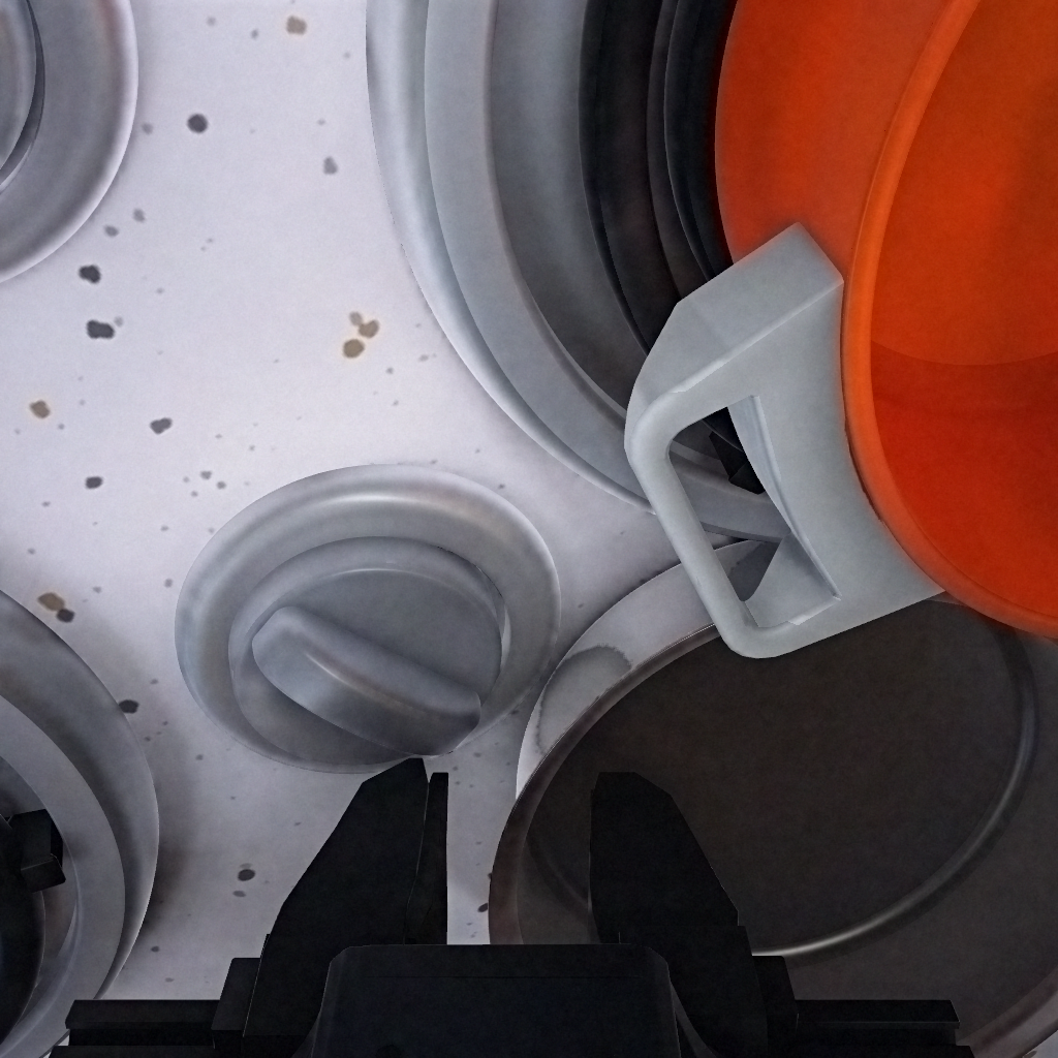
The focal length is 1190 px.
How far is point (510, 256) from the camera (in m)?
0.130
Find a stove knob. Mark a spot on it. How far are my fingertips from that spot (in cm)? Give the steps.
Where the fingertips would meet: at (511, 823), depth ≈ 17.2 cm
Stove knob: at (350, 678), depth ≈ 15.1 cm
Ahead = object depth - fingertip depth = 15.1 - 17.2 = -2.1 cm
Right of the fingertips ≈ -2.0 cm
Down from the fingertips ≈ -2.4 cm
Distance = sqrt(ahead^2 + right^2 + down^2) = sqrt((-2.1)^2 + (-2.0)^2 + (-2.4)^2) = 3.8 cm
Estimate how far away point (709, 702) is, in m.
0.187
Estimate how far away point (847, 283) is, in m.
0.084
